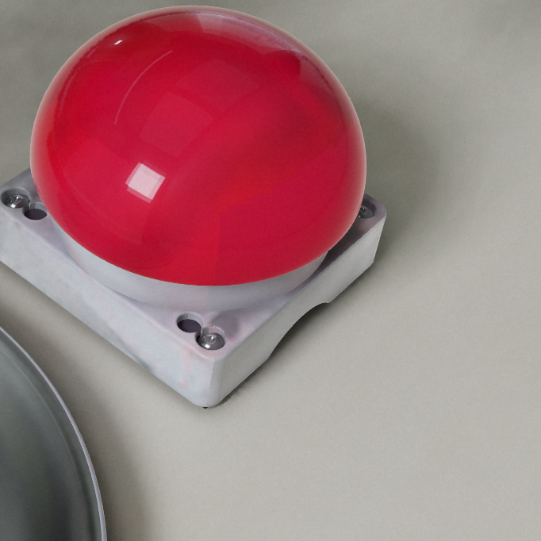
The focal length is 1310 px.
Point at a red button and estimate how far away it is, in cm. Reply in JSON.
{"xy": [176, 176], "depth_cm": 31.3}
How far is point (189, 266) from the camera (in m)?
0.32
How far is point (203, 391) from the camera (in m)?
0.34
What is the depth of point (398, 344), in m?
0.37
